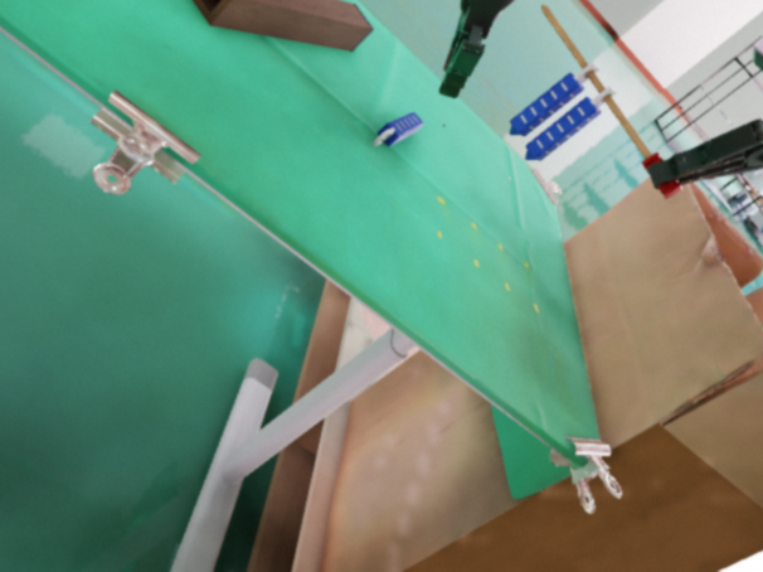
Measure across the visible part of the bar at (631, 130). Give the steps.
Physical size ≈ 9.6 cm
Edge pixels: (607, 94), (653, 163)
Size in pixels = √((653 − 607)² + (163 − 94)²) = 83 px
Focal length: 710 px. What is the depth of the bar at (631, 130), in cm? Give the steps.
Depth = focal length × physical size ÷ size in pixels = 710 × 9.6 ÷ 83 = 82.1 cm
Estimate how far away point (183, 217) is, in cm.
151.8
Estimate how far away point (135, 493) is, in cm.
106.8
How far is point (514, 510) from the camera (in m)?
0.819
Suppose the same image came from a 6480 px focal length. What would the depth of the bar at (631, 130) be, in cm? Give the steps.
Depth = focal length × physical size ÷ size in pixels = 6480 × 9.6 ÷ 83 = 749.5 cm
